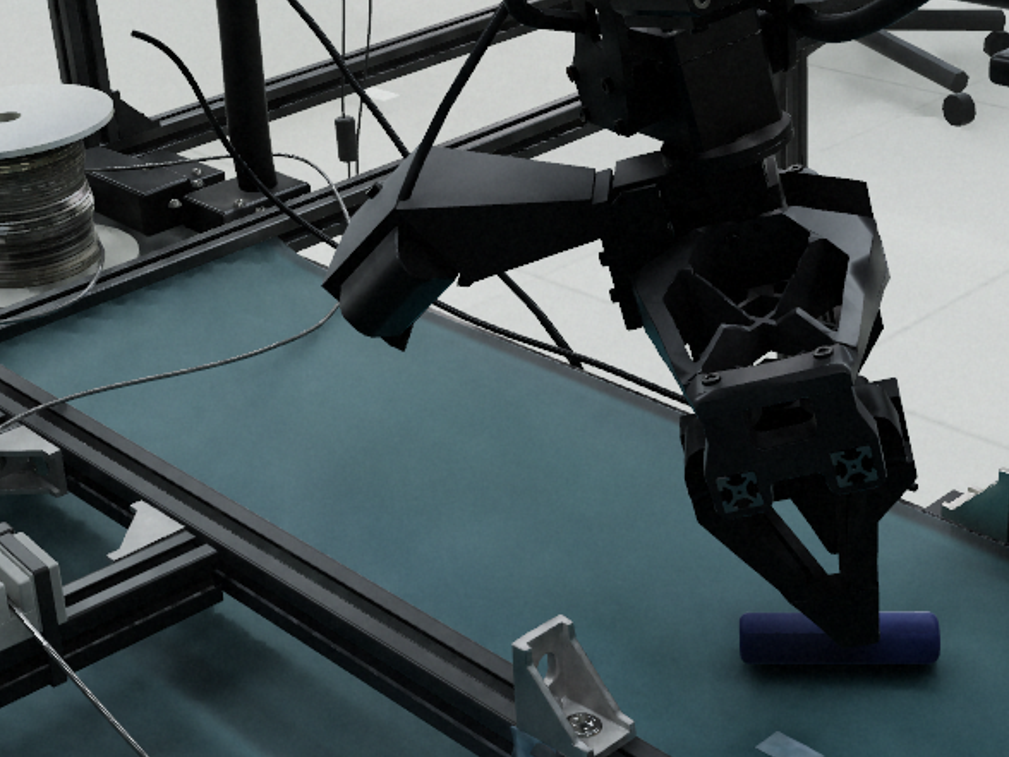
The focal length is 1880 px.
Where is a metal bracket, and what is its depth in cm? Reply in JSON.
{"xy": [584, 730], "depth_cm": 50.2}
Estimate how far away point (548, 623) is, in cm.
50.8
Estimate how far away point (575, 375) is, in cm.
78.7
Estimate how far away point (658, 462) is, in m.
0.715
